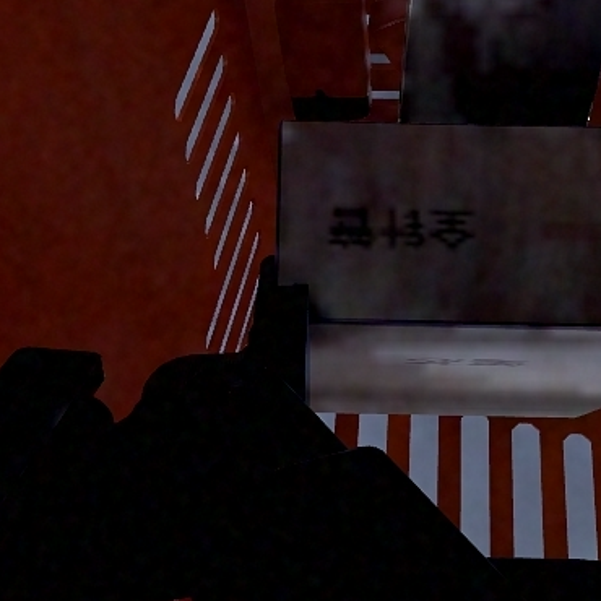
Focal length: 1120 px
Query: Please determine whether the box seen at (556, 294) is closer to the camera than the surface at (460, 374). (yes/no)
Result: yes
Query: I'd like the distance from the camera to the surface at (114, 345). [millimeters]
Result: Depth: 244 mm.
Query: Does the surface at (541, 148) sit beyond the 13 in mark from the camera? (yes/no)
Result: no
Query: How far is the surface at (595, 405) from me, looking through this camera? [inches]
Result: Close to 9.9 in.
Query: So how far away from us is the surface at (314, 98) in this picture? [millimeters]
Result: I'd estimate 304 mm.
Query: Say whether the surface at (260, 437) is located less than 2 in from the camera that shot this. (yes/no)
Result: no
